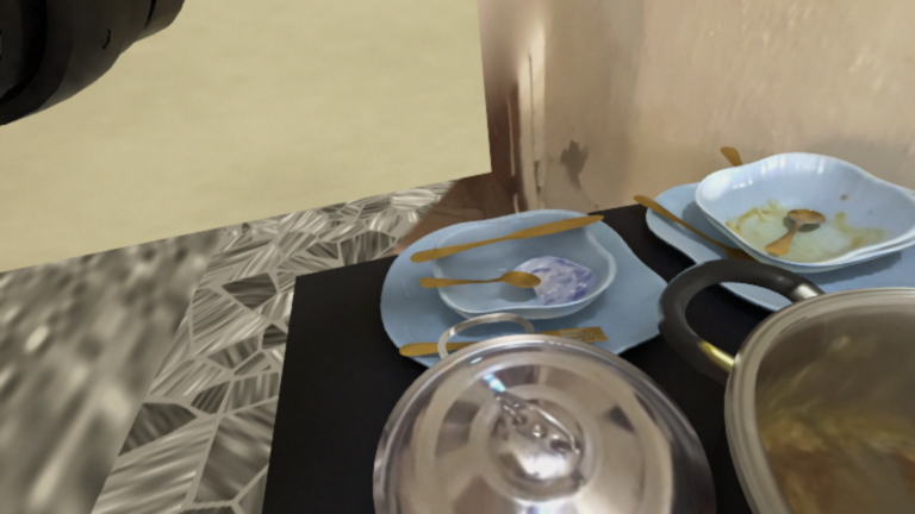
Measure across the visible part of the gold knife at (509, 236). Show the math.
True span ≈ 21.2 cm
Endpoints: (409, 259), (603, 216)
Span in pixels = √((603 − 409)² + (259 − 216)²) = 199 px
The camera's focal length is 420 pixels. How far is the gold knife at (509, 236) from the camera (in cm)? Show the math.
Distance from the camera = focal length × true span / span in pixels = 420 × 21.2 / 199 = 44.7 cm
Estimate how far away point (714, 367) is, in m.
0.214
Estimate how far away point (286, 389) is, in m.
0.361
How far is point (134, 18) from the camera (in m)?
0.126
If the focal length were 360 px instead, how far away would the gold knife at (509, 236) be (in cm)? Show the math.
Distance from the camera = focal length × true span / span in pixels = 360 × 21.2 / 199 = 38.4 cm
